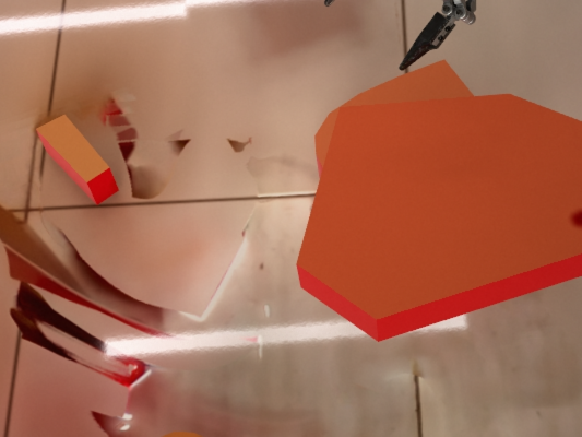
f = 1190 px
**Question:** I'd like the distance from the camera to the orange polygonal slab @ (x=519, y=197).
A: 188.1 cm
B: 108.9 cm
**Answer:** B

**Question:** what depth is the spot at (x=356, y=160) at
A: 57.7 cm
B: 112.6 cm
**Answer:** B

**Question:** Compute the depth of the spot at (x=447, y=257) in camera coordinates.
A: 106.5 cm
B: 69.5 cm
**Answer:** A

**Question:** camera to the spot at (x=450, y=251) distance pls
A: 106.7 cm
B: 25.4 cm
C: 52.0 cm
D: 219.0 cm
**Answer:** A

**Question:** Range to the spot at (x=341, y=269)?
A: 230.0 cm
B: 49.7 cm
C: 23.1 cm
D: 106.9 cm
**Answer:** D

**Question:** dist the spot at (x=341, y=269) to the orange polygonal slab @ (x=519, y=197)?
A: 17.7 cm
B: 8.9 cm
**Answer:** A

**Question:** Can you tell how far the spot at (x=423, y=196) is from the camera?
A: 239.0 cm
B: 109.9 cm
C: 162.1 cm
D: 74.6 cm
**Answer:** B

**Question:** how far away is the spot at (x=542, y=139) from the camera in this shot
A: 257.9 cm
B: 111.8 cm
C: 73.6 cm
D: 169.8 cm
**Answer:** B

